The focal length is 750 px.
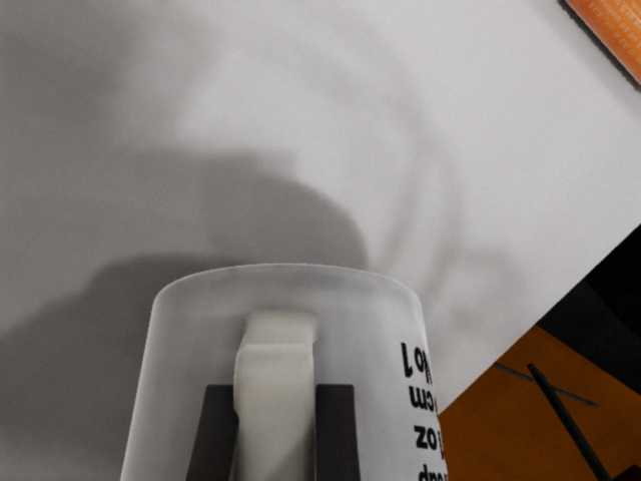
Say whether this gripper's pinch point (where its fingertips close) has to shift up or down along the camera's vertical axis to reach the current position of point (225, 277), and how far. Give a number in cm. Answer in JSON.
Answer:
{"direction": "up", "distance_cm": 2.7}

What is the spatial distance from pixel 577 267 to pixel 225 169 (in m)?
0.13

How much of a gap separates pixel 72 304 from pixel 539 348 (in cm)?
106.2

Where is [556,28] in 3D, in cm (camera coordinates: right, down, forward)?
(7.3, -6.5, 23.1)

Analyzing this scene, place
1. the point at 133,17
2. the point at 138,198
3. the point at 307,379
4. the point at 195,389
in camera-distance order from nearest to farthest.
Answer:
the point at 307,379 → the point at 195,389 → the point at 133,17 → the point at 138,198

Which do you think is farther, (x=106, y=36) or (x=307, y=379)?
(x=106, y=36)

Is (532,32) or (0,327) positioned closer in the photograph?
(532,32)

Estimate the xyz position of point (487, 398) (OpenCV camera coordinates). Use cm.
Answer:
(27.6, 26.1, 124.0)

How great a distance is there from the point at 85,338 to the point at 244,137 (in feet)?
0.30

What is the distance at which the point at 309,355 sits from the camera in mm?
142

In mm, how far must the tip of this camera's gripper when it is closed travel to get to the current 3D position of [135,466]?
52

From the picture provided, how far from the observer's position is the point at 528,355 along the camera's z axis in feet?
3.97

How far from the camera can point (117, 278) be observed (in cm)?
24.9

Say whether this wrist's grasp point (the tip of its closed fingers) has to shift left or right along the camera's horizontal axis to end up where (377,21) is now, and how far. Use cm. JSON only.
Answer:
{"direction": "right", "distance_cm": 2.4}

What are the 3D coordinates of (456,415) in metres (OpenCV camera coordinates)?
(0.226, 0.291, 1.247)

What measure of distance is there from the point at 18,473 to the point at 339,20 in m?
0.20

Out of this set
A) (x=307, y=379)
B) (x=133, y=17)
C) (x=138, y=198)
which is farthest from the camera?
(x=138, y=198)

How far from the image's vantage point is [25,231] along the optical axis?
23.7 centimetres

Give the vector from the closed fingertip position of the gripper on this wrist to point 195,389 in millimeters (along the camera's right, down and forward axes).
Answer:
(-21, -1, 27)

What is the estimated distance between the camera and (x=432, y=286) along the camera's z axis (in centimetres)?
26.7

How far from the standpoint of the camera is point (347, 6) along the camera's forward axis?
0.719 feet

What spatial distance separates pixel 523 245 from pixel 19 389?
184mm

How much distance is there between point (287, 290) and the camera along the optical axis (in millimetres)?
180

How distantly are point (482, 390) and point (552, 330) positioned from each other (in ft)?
0.49

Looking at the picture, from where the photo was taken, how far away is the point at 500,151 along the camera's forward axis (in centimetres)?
24.7

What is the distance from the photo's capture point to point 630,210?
0.26m

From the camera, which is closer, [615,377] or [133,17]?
[133,17]
